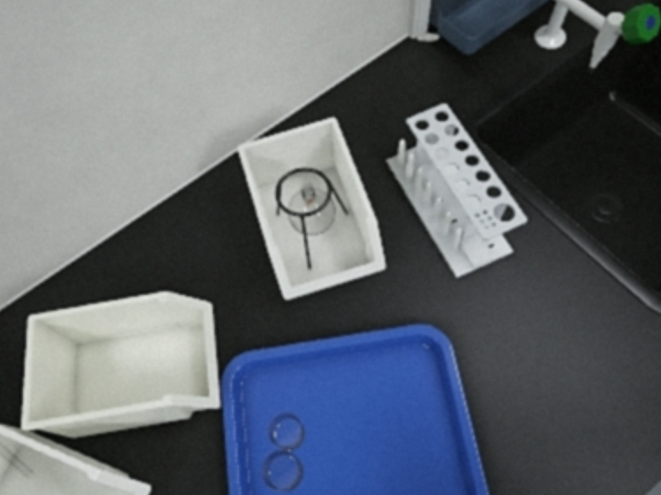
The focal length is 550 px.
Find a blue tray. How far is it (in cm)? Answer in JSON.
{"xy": [370, 469], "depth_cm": 74.7}
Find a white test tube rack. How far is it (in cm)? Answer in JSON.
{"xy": [473, 234], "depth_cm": 85.2}
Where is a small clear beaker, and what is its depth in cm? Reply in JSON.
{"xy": [283, 425], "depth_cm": 77.5}
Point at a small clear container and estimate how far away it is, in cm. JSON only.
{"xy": [276, 466], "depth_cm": 75.5}
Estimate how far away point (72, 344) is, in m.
0.846
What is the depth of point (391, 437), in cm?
76.0
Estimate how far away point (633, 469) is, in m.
0.722
